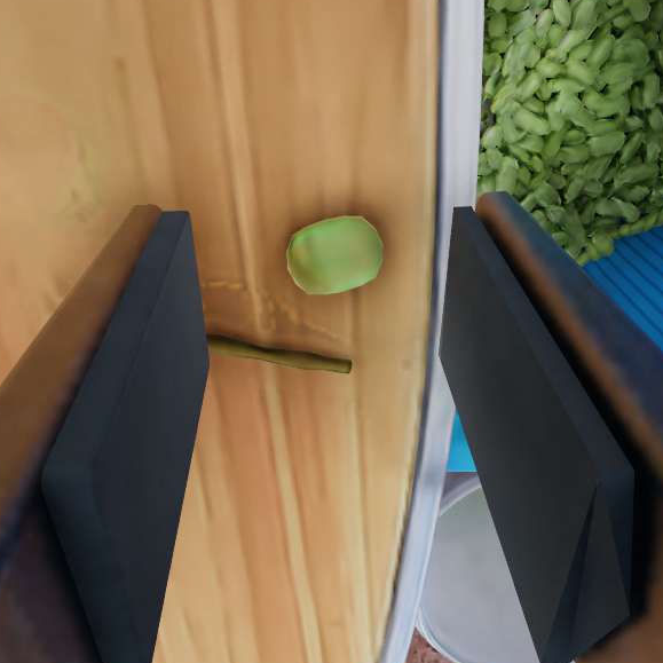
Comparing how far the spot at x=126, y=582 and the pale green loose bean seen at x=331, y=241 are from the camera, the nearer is the spot at x=126, y=582.
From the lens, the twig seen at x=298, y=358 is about 10.2 cm away.
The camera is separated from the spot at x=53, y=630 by 3.8 cm.
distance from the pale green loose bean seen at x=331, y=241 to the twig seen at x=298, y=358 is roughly 2.2 cm
